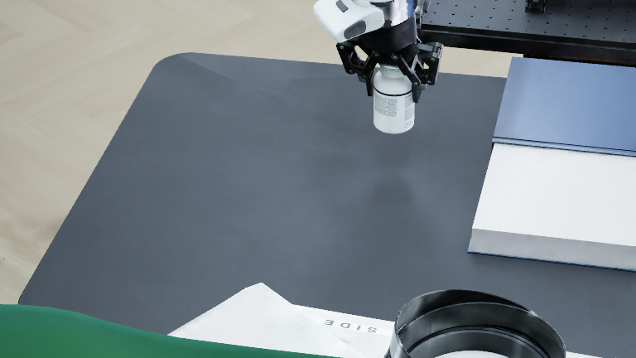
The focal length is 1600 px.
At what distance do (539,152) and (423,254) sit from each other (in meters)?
0.24

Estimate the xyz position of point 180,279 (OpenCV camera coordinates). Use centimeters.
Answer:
(-17.8, 13.1, 207.8)

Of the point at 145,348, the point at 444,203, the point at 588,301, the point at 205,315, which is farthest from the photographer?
the point at 444,203

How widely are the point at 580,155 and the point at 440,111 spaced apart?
0.27m

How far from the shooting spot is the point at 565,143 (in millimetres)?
2225

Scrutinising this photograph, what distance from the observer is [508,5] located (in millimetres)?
2564

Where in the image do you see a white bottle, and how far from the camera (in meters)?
(386,115), 2.177 meters

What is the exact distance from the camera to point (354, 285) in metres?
2.06

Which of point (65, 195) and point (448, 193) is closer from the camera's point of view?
point (448, 193)

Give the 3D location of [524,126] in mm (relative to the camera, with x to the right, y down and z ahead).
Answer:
(291, -74, 2259)

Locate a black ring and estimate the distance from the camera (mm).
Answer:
[493,326], 1802 mm

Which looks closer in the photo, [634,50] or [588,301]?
[588,301]

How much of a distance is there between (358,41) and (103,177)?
43.5 centimetres

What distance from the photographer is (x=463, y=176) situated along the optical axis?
7.385ft

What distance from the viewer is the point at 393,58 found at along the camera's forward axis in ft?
6.90

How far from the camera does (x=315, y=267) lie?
6.859ft

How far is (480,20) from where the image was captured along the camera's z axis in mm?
2527

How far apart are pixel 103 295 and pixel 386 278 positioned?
1.197 ft

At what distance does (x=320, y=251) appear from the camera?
2118mm
